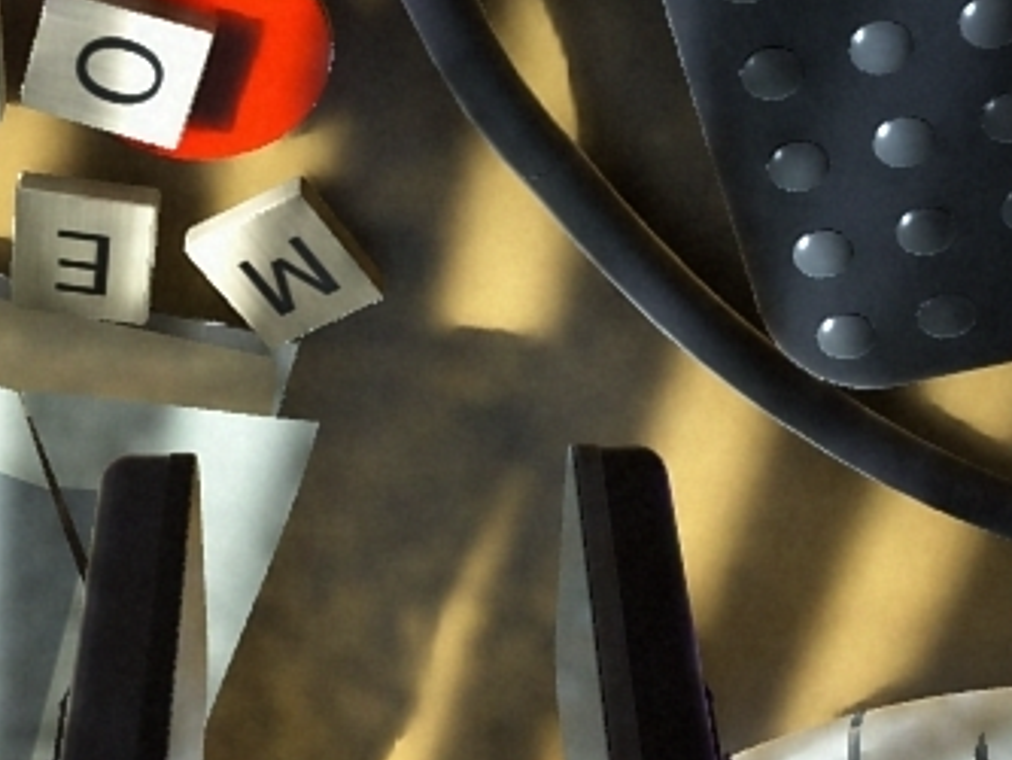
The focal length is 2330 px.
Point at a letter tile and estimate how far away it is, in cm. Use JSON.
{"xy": [150, 62], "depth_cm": 27.6}
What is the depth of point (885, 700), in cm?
35.1
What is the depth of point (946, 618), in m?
0.34
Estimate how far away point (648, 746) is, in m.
0.13
